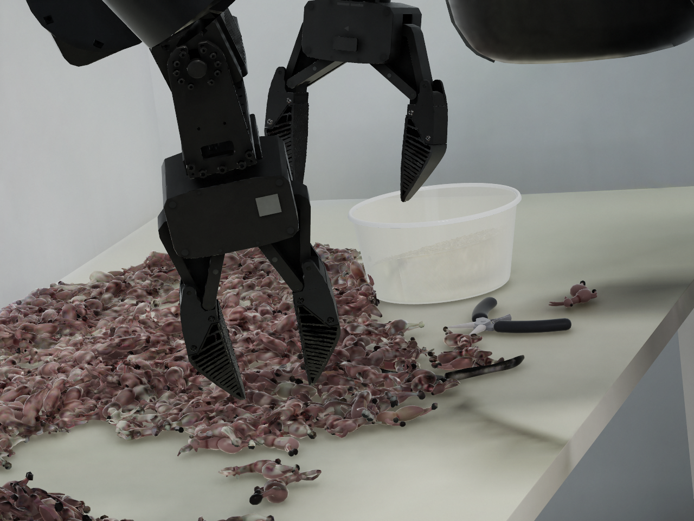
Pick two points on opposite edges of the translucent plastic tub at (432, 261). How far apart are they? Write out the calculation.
Real size ≈ 12.7 cm
Opposite edges: (361, 253), (513, 234)
Size in pixels = √((513 − 361)² + (253 − 234)²) = 153 px
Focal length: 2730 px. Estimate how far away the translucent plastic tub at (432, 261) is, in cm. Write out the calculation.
Distance from the camera = focal length × real size / size in pixels = 2730 × 12.7 / 153 = 226.6 cm
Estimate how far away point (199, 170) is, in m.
1.65
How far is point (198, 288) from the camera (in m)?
1.73
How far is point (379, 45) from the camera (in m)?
2.15
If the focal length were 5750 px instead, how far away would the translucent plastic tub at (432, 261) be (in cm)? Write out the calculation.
Distance from the camera = focal length × real size / size in pixels = 5750 × 12.7 / 153 = 477.3 cm
